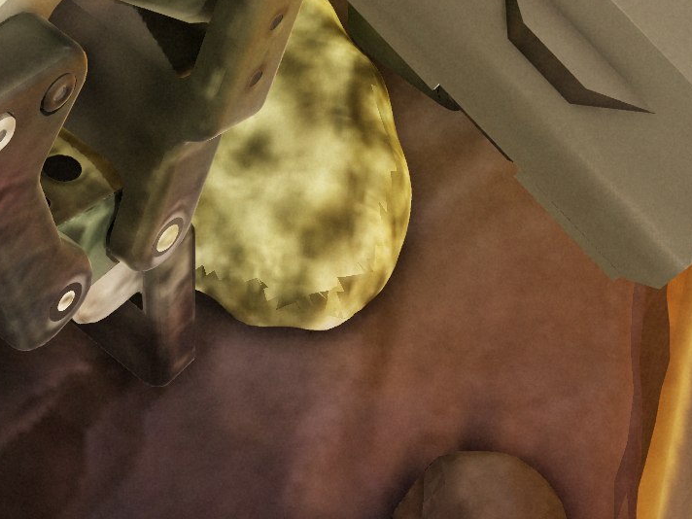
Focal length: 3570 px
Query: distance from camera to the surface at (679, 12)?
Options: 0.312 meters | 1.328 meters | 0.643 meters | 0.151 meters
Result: 0.312 meters
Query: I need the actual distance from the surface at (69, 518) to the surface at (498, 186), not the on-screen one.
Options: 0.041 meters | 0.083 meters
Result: 0.083 meters
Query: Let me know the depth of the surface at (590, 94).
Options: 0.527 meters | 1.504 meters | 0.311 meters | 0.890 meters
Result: 0.311 meters
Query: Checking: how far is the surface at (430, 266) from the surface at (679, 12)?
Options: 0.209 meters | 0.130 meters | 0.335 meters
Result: 0.209 meters
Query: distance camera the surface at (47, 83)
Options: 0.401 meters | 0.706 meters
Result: 0.401 meters
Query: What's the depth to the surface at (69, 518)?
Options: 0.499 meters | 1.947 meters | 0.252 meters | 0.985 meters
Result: 0.499 meters
